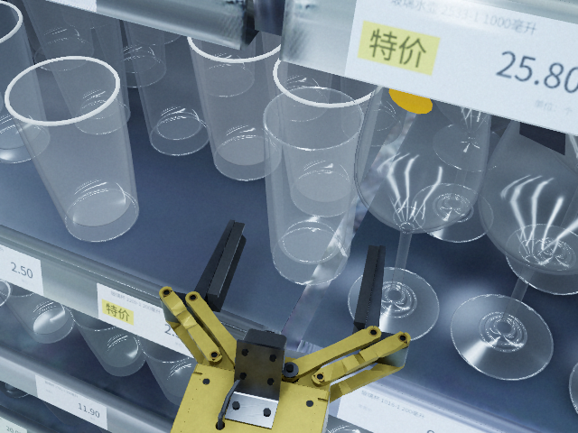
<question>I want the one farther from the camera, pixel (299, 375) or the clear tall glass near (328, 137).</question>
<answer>clear tall glass near (328, 137)</answer>
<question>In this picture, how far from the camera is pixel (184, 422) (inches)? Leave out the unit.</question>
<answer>14.7</answer>
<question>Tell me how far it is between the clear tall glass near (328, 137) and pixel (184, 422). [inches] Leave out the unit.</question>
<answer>8.6</answer>
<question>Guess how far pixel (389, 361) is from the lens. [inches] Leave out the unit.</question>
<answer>16.9</answer>
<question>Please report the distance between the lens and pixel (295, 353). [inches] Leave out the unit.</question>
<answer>16.3</answer>
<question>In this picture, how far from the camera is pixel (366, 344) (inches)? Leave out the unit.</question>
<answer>16.3</answer>
